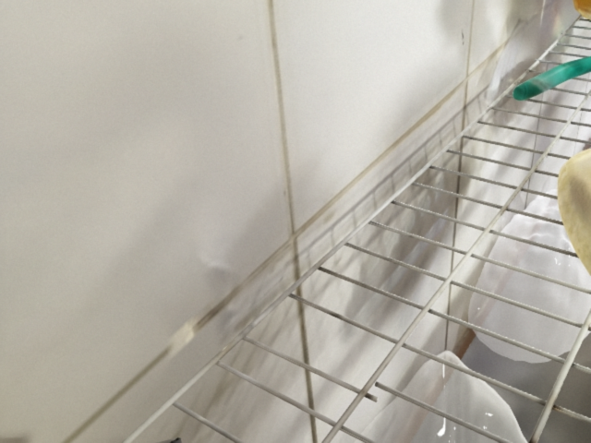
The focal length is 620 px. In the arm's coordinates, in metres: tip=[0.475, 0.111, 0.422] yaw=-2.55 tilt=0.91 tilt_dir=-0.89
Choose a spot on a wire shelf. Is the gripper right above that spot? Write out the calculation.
Wire shelf: pixel (572, 353)
Spot straight below the gripper: below the image
Error right in the image ≈ 0.144 m
Error up in the image ≈ 0.105 m
Image right, in the arm's axes = (cos(yaw), sin(yaw)) = (cos(-2.55), sin(-2.55)) = (-0.830, -0.558)
Image up, in the arm's axes = (-sin(yaw), cos(yaw)) = (0.558, -0.830)
Move = error right × image right + error up × image up = 0.144 × (-0.830, -0.558) + 0.105 × (0.558, -0.830) = (-0.061, -0.168) m
Target = tip + move = (0.475, 0.111) + (-0.061, -0.168) = (0.414, -0.057) m
Distance to move = √((-0.061)² + (-0.168)²) = 0.179 m
Lined up (within 0.02 m)? 0.179 ≥ 0.02, so no
